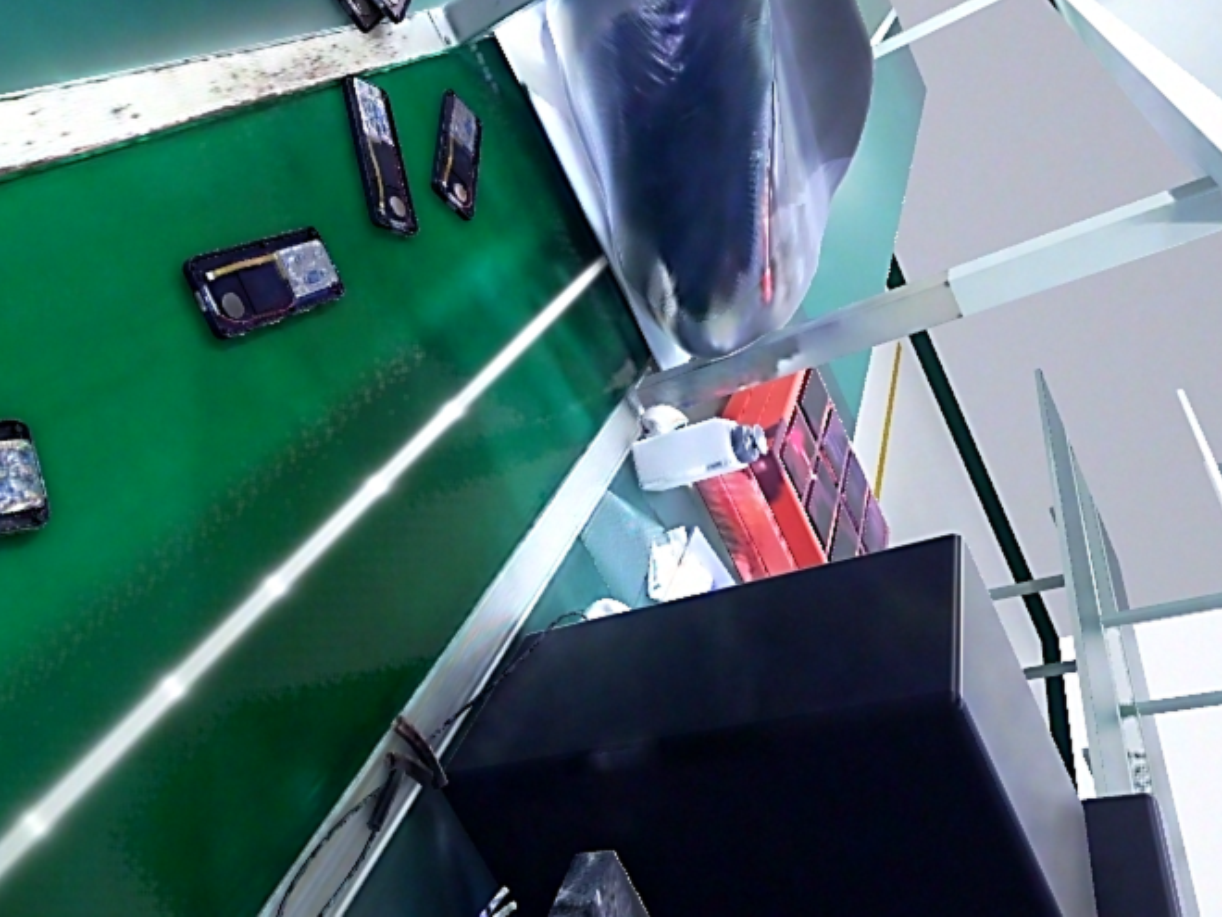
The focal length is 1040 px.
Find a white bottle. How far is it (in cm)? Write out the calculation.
Location: (671, 456)
Endpoints: (637, 468), (731, 442)
Apparent size = √((731 − 637)² + (468 − 442)²) = 98 px
True size ≈ 10.2 cm
Distance = focal length × true size ÷ apparent size = 1040 × 10.2 ÷ 98 = 108.2 cm
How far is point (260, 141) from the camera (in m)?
0.745
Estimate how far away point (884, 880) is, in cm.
57.6
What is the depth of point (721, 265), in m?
1.044
